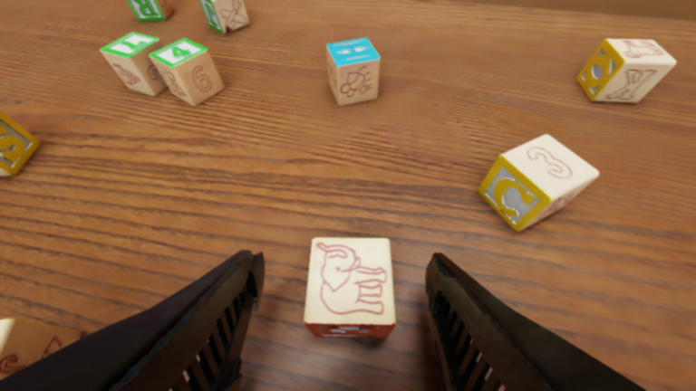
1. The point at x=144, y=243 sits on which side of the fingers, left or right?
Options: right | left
left
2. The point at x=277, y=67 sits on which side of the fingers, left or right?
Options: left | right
left
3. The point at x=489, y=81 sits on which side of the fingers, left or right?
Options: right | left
right
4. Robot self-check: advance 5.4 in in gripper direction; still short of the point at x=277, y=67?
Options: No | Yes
Yes
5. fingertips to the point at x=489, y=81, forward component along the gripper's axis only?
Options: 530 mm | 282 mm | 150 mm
150 mm
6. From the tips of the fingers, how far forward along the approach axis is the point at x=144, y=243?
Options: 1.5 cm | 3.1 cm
3.1 cm
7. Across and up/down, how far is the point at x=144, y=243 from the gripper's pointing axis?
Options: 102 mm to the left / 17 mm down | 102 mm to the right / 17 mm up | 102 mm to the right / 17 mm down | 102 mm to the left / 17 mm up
102 mm to the left / 17 mm down
